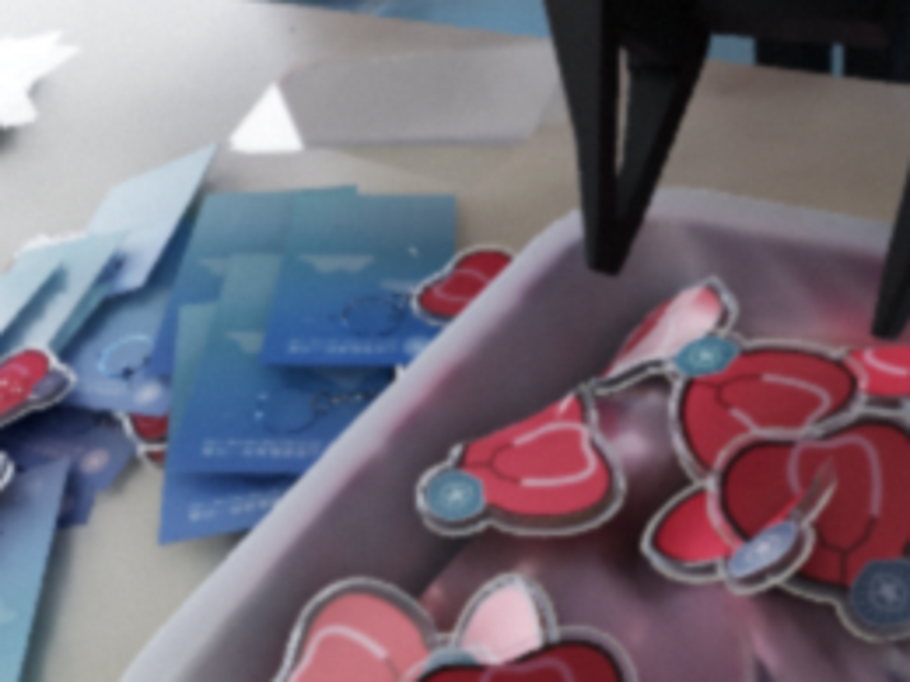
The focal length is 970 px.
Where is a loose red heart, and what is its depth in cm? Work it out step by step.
Pixel: (554, 477)
Edges: (434, 530), (611, 444)
Span in the image = sqrt((611 - 434)^2 + (530 - 444)^2) = 197 px
True span ≈ 5.3 cm
Depth = focal length * true span / span in the image = 970 * 5.3 / 197 = 26.1 cm
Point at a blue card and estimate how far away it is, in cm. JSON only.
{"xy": [204, 271], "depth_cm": 46.3}
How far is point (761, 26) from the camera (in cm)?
26.1
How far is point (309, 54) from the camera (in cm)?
65.3
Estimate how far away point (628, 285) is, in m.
0.322
